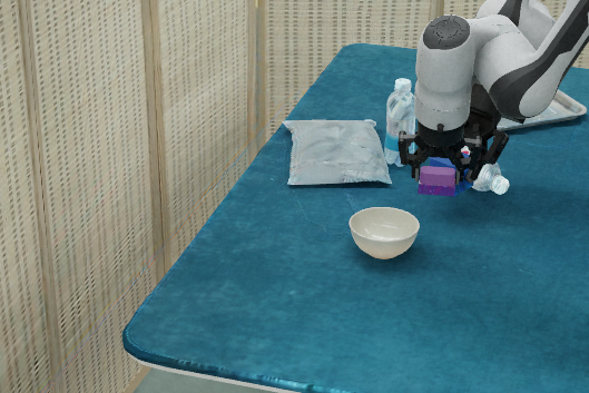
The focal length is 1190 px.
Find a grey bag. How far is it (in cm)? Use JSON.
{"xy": [334, 139], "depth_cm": 236.4}
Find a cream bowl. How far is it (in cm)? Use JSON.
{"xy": [373, 237], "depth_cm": 204.4}
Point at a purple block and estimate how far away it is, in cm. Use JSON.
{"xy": [442, 178], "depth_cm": 199.8}
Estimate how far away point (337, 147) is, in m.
2.33
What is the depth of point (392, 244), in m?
1.95
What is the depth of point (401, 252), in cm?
198.0
